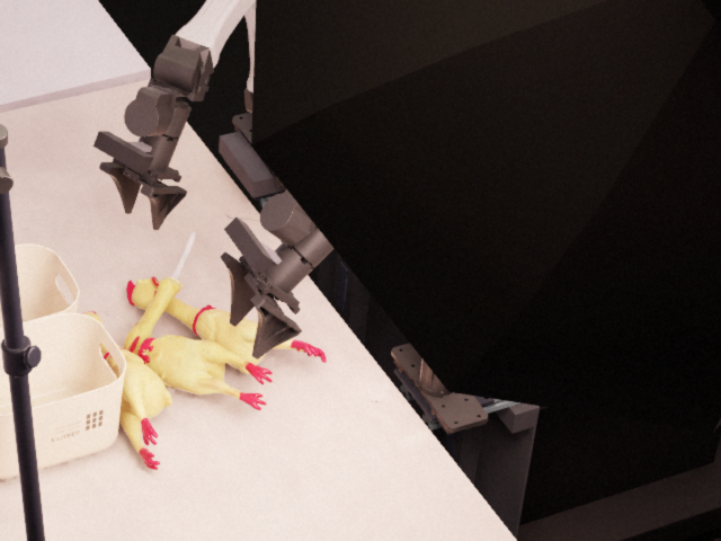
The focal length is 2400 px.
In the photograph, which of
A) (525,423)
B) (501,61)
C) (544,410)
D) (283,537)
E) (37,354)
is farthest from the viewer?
(544,410)

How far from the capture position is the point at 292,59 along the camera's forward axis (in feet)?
7.637

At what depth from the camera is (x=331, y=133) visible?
229.1 cm

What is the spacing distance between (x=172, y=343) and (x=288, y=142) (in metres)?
1.414

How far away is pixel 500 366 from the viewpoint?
233.6cm

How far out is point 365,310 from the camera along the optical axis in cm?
426.3

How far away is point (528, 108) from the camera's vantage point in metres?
2.253

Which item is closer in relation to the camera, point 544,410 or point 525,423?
point 525,423

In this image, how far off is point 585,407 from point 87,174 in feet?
6.110

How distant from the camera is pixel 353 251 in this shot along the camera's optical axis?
91.82 inches

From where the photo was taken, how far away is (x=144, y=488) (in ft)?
11.595

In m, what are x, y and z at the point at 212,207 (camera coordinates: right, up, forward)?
(-0.251, 0.106, 4.066)

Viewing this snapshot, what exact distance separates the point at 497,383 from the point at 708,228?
0.835 feet

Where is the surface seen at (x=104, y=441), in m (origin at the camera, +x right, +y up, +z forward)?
(-0.380, -0.253, 3.563)

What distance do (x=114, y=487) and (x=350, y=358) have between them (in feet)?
1.546

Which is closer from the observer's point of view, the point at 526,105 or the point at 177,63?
the point at 526,105

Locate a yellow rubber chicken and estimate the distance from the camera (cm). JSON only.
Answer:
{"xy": [162, 355], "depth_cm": 368.7}

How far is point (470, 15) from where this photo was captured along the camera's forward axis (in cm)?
226.1
